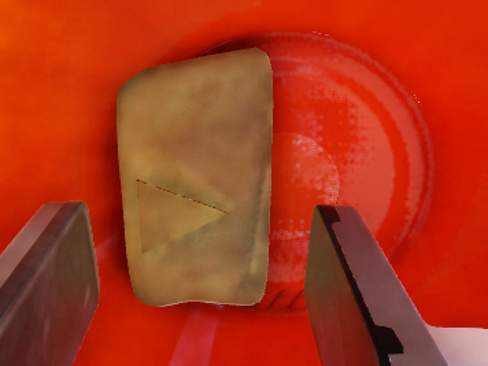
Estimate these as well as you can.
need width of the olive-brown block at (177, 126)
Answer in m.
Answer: Somewhere near 0.036 m.
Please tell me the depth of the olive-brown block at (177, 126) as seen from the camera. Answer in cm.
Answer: The camera is 9.9 cm from the olive-brown block at (177, 126).
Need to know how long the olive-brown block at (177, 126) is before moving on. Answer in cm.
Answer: Around 6.2 cm, longest side.
